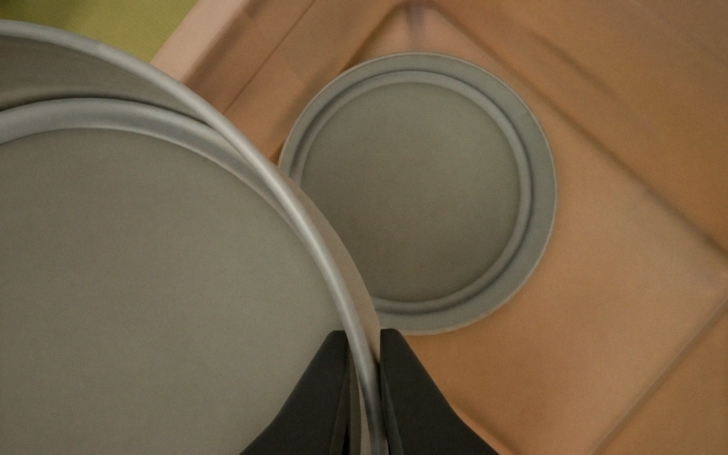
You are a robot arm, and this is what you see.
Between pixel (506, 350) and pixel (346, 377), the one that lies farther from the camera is pixel (506, 350).
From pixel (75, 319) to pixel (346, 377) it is 7.8 cm.
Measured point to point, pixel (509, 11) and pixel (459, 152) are 8.7 cm apart.
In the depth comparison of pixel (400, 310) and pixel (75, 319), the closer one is pixel (75, 319).
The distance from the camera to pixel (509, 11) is 31.2 cm.
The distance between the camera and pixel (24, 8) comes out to 37.7 cm.
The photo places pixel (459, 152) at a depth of 37.1 cm.
